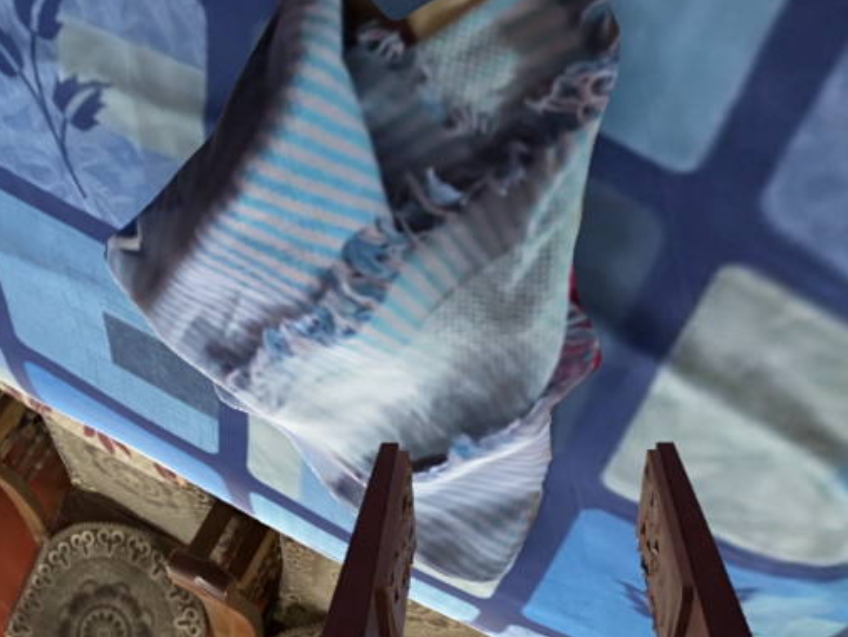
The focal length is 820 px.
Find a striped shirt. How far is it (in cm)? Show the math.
Position in the image: (382, 171)
Edges: (226, 103), (588, 317)
Size in the image = √((588 - 226)² + (317 - 103)²) = 421 px
True size ≈ 17.4 cm
Distance = focal length × true size / size in the image = 820 × 17.4 / 421 = 33.9 cm
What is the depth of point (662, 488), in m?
0.144
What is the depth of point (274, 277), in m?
0.324
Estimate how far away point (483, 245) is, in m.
0.335
